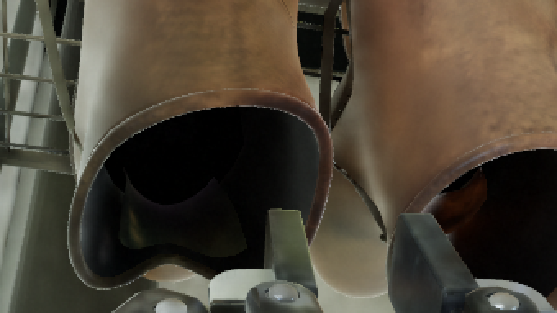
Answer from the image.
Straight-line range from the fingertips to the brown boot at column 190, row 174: 0.27 m.
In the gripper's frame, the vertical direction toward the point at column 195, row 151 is down.
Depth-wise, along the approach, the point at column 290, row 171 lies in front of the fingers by 0.09 m.
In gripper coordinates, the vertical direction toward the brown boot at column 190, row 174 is down.
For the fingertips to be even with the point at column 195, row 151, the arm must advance 0.25 m.
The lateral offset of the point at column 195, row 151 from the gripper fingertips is 0.04 m to the left.
